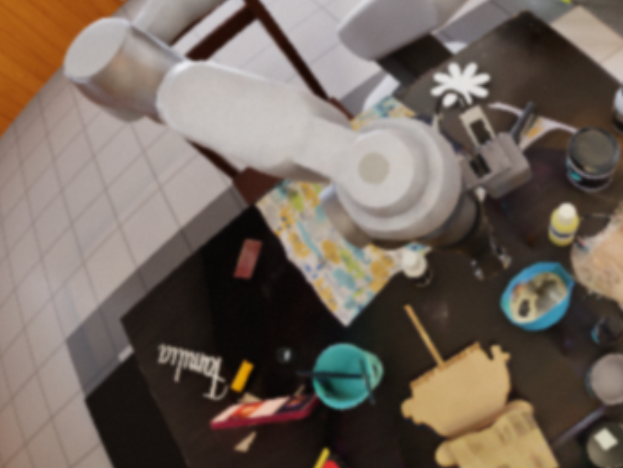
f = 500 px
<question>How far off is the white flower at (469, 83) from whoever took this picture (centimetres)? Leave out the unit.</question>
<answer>78.2</answer>
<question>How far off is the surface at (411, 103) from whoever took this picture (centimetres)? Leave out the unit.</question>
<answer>82.0</answer>
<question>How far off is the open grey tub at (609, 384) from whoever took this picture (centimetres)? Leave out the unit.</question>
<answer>55.6</answer>
